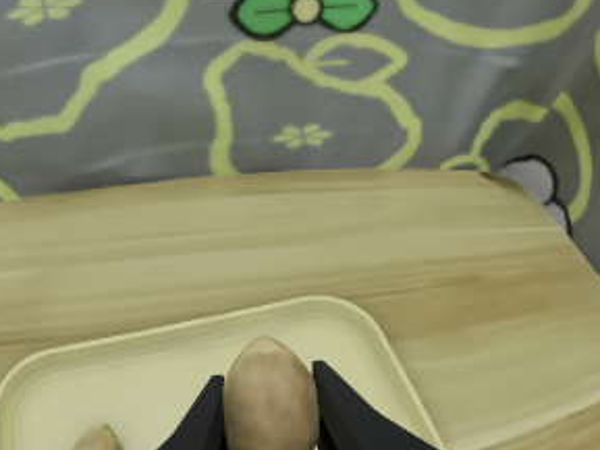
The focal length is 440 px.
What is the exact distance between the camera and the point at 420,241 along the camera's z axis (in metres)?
0.332

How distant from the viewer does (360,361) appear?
0.239 meters

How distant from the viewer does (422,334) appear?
0.863 feet

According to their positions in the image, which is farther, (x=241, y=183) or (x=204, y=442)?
(x=241, y=183)

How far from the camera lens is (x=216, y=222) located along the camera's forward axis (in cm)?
31.8

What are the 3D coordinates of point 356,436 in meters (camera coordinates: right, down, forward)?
(0.010, 0.035, 0.066)

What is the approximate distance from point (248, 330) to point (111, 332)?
0.082m

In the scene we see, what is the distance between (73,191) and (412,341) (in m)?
0.286

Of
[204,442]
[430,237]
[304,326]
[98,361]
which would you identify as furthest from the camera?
[430,237]

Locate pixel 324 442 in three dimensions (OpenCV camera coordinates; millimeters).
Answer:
(7, 51, 94)

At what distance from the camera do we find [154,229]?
1.002 feet

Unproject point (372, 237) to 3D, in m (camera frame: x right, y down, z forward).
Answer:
(0.055, 0.009, 0.327)

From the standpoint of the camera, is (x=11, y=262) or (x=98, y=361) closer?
(x=98, y=361)

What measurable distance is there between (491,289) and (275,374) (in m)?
0.254

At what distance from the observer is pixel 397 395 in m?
0.220

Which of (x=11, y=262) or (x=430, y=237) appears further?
(x=430, y=237)

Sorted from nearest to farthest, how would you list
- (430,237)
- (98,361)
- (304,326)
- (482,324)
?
(98,361), (304,326), (482,324), (430,237)

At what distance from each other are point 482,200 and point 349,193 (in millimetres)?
134

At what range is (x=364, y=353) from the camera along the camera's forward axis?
24.4cm

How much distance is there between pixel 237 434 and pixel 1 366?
196mm

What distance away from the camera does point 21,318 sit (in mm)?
231

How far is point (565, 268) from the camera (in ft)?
1.105

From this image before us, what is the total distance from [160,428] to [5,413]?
3.37 inches
